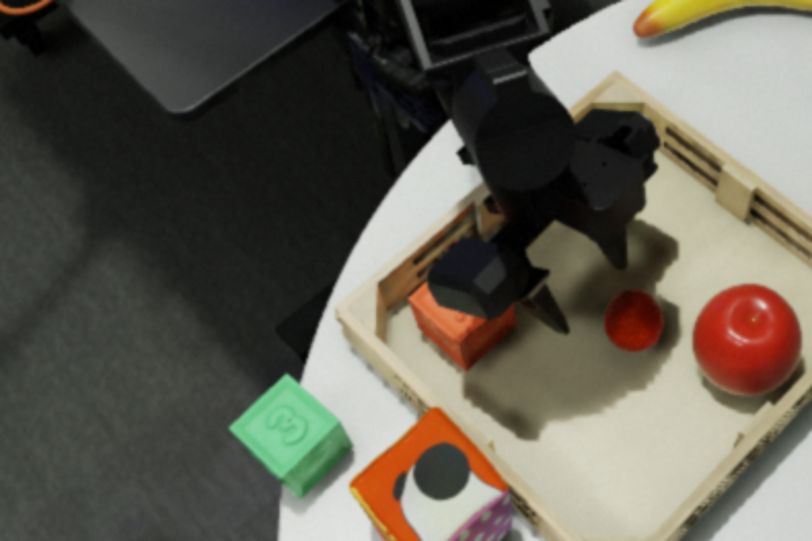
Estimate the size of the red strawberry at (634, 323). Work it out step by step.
Physical size ≈ 4.6 cm
Edges: (634, 287), (634, 351)
Apparent size = 351 − 287 = 64 px
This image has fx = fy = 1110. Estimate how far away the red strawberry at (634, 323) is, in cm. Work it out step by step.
Distance from the camera = focal length × physical size / apparent size = 1110 × 4.6 / 64 = 79.8 cm
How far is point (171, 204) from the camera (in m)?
1.79
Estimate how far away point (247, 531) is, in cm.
152.6
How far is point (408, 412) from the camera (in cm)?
81.8
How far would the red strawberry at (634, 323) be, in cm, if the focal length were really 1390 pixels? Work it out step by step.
Distance from the camera = focal length × physical size / apparent size = 1390 × 4.6 / 64 = 99.9 cm
